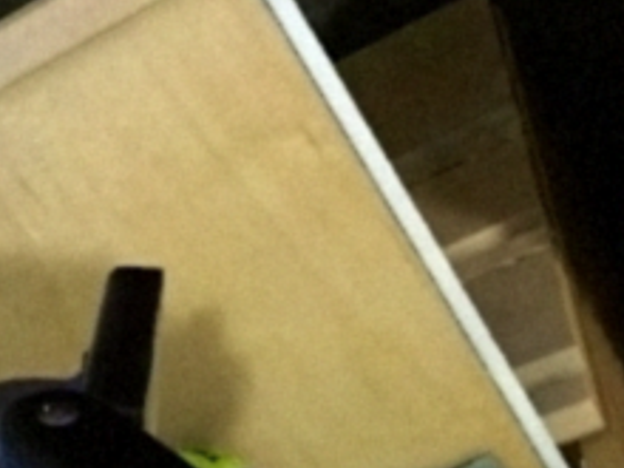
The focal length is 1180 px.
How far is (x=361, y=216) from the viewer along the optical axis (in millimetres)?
455

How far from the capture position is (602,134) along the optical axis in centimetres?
119.3

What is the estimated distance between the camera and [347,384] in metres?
0.496

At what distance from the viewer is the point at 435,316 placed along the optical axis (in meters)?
0.477

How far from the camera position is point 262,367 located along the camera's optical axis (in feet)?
1.616

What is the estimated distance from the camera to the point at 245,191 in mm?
451

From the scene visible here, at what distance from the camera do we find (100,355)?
12.8 cm

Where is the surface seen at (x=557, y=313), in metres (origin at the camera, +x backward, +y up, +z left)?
(-0.593, -0.040, -0.123)

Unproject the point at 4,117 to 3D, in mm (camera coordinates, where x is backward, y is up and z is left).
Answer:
(-439, 43, 115)

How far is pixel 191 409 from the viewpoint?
1.659 ft

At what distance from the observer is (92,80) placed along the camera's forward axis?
1.410 ft
